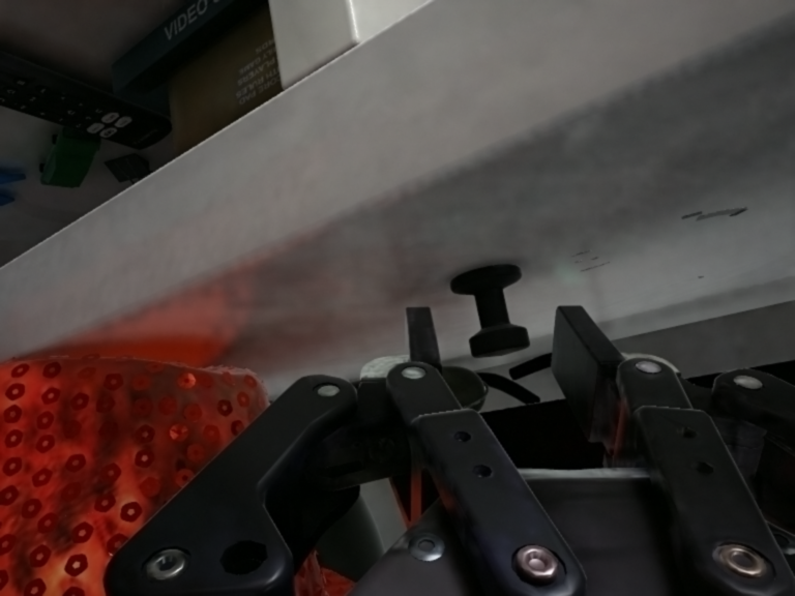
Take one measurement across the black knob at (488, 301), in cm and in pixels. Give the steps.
Real size: about 2.3 cm
Edges: (484, 267), (495, 355)
Size in pixels = sqrt((495 - 484)^2 + (355 - 267)^2) = 89 px
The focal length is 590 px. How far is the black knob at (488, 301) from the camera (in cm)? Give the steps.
Distance from the camera = focal length * real size / size in pixels = 590 * 2.3 / 89 = 15.2 cm
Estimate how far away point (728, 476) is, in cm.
8.7
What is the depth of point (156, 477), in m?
0.148
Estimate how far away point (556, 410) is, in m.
0.341
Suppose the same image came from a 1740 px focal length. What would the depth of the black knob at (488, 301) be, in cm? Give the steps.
Distance from the camera = focal length * real size / size in pixels = 1740 * 2.3 / 89 = 45.0 cm
